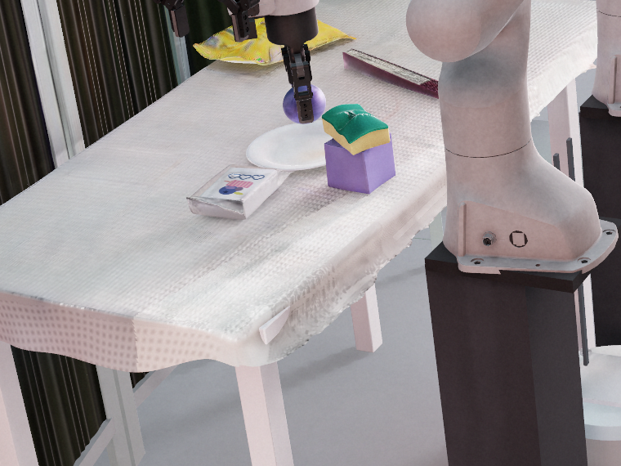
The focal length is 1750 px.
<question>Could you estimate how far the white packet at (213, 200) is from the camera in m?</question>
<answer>2.42 meters</answer>
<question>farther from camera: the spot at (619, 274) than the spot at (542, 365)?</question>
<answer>Yes</answer>
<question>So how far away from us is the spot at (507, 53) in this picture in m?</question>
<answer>2.13 meters</answer>
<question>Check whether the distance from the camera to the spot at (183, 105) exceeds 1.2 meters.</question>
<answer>Yes</answer>
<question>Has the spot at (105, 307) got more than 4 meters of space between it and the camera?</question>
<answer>No</answer>
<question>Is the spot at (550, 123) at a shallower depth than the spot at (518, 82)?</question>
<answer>No</answer>
